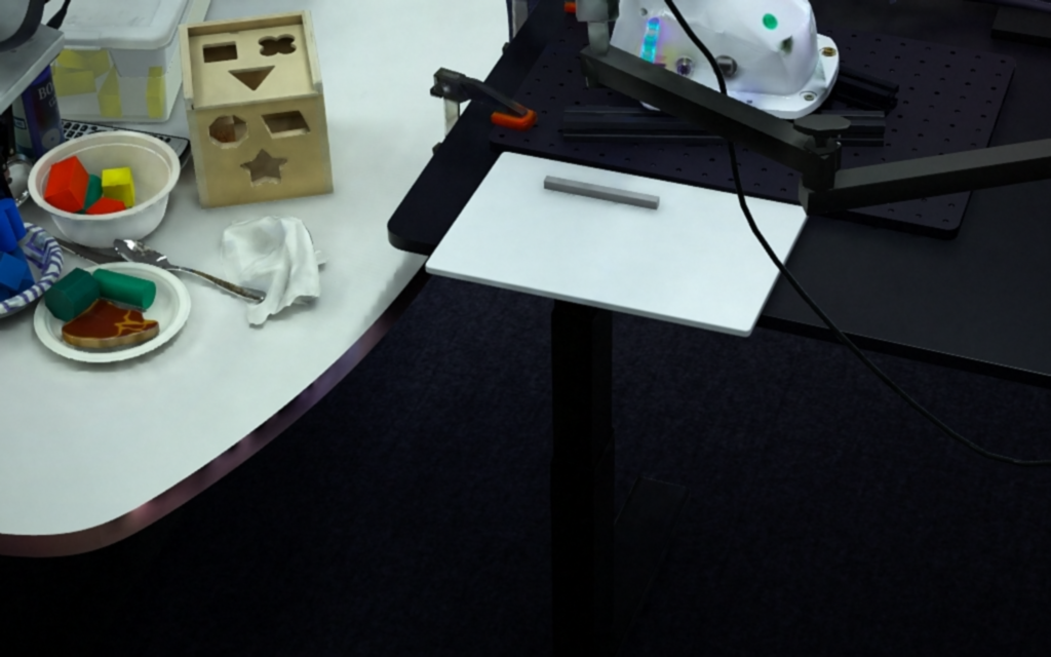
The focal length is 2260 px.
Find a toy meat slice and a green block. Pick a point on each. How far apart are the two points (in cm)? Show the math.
Toy meat slice: pixel (90, 329), depth ≈ 219.7 cm
Green block: pixel (59, 299), depth ≈ 220.8 cm
Difference in the image plane ≈ 4.4 cm
Depth difference = 220.8 - 219.7 = 1.1 cm
Distance = sqrt(difference in the image plane^2 + depth difference^2) = sqrt(4.4^2 + 1.1^2) = 4.5 cm
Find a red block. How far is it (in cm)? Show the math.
Location: (71, 177)
Edges: (48, 179), (87, 187)
Span in the image = sqrt((87 - 48)^2 + (187 - 179)^2) = 40 px
Physical span ≈ 4.0 cm
Depth = focal length * physical span / span in the image = 2260 * 4.0 / 40 = 226.0 cm
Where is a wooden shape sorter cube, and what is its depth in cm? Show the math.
Location: (271, 61)
Edges: (244, 16), (265, 201)
Span in the image = sqrt((265 - 244)^2 + (201 - 16)^2) = 186 px
Physical span ≈ 19.7 cm
Depth = focal length * physical span / span in the image = 2260 * 19.7 / 186 = 239.4 cm
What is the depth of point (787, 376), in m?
3.269
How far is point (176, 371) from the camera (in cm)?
217.2
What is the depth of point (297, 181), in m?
2.364
